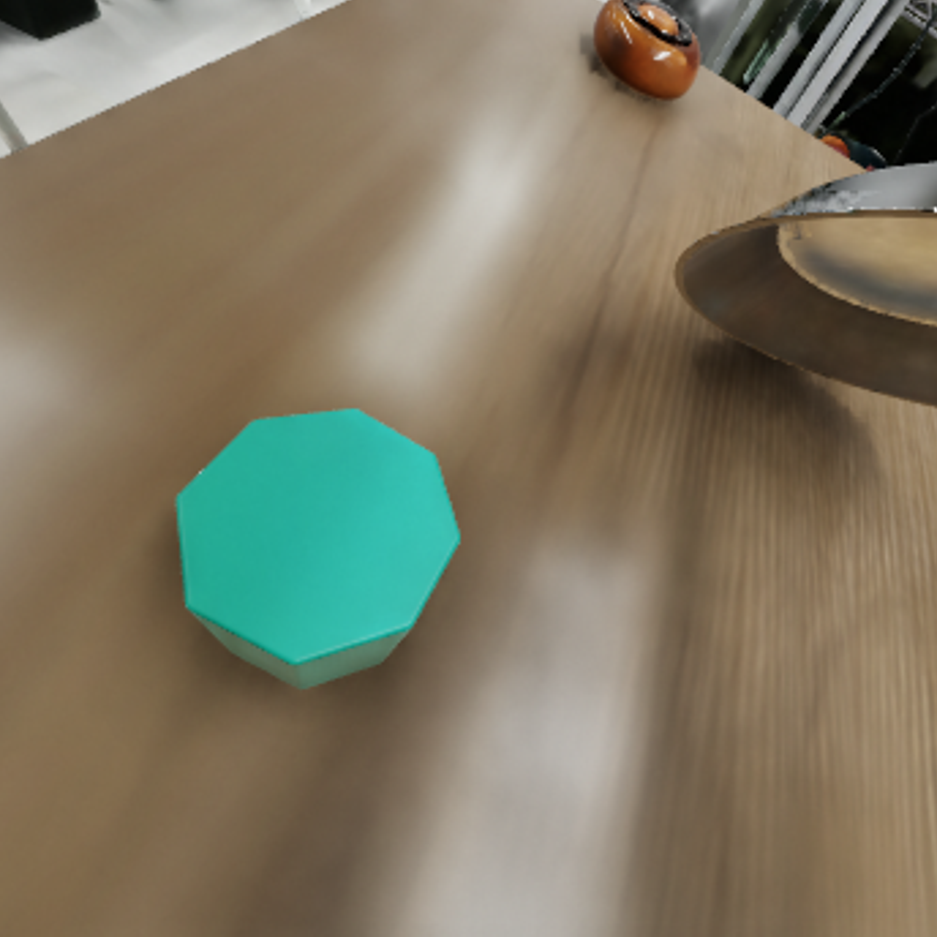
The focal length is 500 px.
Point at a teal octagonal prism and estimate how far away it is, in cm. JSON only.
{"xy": [290, 505], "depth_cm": 7.2}
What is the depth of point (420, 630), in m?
0.109
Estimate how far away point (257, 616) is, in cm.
6.4
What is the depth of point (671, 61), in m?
0.263
